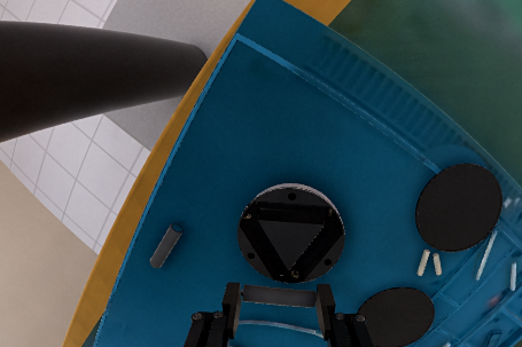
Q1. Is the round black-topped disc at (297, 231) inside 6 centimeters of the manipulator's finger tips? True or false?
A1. true

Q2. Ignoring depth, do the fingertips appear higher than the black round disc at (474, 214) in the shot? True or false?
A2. false

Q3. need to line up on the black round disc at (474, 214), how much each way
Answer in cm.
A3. right by 13.4 centimeters and up by 3.8 centimeters

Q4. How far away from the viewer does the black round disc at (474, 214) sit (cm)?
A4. 18.7 centimeters

